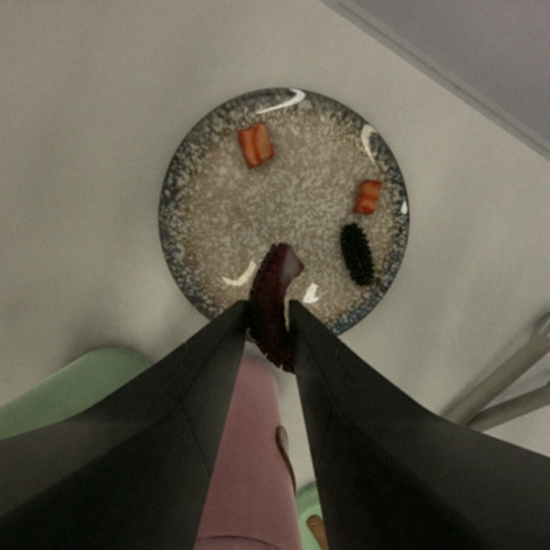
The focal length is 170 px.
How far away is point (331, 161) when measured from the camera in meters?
0.197

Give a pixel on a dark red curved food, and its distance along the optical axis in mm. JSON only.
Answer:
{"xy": [270, 333], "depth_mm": 75}

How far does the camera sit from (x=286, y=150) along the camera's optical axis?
190mm

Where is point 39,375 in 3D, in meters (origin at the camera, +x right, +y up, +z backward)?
(-0.272, -0.116, -0.198)

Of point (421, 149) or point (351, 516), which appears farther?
point (421, 149)

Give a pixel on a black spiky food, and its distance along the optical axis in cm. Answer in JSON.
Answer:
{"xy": [364, 262], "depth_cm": 19.0}

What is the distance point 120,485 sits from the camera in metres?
0.022

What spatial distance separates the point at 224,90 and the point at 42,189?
22.0 cm

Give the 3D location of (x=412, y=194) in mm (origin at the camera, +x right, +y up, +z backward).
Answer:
(182, 106, -226)

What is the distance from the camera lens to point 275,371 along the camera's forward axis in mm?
230

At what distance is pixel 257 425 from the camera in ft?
0.448

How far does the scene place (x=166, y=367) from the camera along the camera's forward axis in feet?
0.131

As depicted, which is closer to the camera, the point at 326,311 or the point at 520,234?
the point at 326,311

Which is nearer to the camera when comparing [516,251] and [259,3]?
[259,3]

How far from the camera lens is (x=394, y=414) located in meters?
0.029

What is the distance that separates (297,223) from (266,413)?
0.634 feet

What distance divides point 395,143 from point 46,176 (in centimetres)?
39.8

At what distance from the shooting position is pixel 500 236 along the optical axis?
248 mm

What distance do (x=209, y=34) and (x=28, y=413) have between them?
1.223 feet
